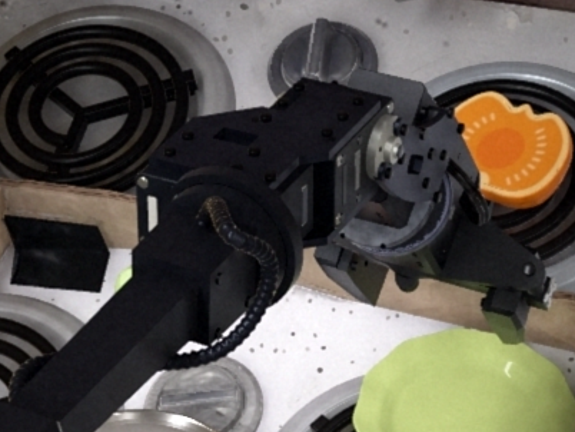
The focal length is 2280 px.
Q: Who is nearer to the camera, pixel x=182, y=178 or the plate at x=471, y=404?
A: Pixel x=182, y=178
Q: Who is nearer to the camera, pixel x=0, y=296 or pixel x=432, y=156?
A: Pixel x=432, y=156
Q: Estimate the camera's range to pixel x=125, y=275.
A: 101 cm
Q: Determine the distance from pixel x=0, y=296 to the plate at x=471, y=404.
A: 23 cm
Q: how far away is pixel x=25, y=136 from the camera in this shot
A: 109 cm
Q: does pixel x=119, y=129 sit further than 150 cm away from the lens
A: No
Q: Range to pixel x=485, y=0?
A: 111 cm
